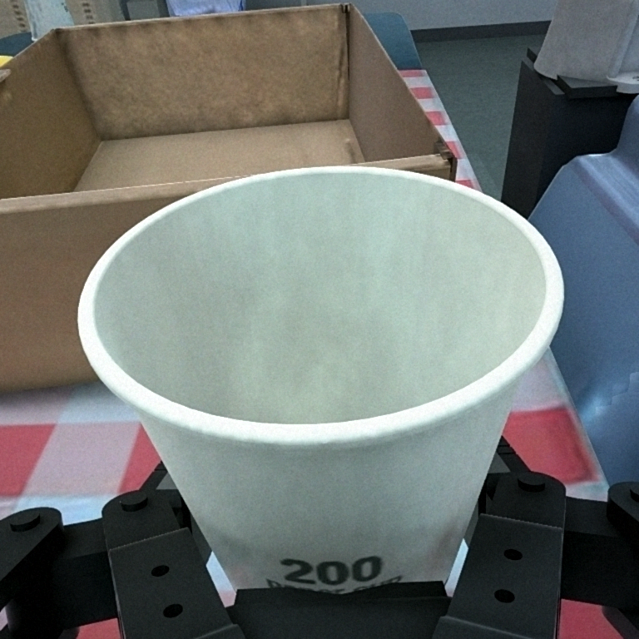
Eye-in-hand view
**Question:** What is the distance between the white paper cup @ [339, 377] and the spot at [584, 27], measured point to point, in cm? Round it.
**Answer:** Roughly 60 cm.

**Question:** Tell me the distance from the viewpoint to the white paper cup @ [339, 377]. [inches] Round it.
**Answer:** It's 6 in away.

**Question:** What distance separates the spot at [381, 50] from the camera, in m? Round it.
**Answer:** Roughly 0.37 m from the viewpoint.

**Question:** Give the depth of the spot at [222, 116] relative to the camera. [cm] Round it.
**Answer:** The depth is 55 cm.

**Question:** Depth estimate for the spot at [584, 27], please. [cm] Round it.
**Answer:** Around 58 cm.

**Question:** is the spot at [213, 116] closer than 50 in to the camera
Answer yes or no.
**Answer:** yes

